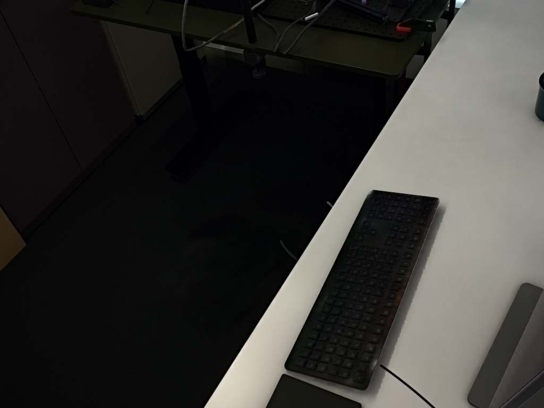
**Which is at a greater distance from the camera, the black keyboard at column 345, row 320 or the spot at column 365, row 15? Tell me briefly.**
Probably the spot at column 365, row 15.

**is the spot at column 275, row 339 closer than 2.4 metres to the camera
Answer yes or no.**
yes

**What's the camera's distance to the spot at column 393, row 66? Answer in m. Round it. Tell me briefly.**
Around 1.6 metres.

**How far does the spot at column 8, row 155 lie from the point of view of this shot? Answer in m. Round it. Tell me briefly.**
I'd estimate 2.3 metres.

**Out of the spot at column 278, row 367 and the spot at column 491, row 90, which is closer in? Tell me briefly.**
The spot at column 278, row 367 is nearer the lens.

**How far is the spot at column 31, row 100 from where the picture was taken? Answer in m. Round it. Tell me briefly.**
Somewhere near 2.3 metres.

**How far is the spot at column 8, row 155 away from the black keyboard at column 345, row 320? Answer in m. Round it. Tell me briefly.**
approx 1.7 metres

